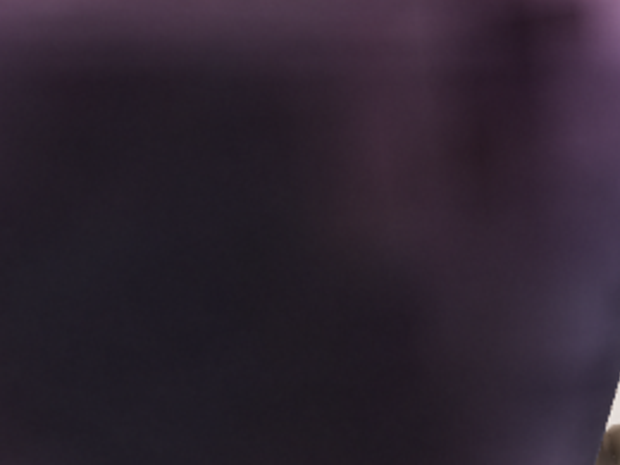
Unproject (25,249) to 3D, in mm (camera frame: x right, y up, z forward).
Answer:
(-19, -1, 120)

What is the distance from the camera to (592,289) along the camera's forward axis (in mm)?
126

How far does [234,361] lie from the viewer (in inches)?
5.12

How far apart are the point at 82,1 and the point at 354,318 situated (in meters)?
0.033

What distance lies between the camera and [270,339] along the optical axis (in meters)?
0.128

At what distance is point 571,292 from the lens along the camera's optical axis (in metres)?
0.126

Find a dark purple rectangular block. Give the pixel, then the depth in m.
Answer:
(394, 234), 0.121 m

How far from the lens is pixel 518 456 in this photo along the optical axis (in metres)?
0.140

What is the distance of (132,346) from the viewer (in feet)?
0.421

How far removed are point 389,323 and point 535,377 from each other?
1.3cm

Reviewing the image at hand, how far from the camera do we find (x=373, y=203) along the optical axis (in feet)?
0.390

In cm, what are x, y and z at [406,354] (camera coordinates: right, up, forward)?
(0.7, -0.9, 13.0)

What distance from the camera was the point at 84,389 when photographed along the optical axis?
13.1 centimetres

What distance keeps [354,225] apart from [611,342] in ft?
0.075
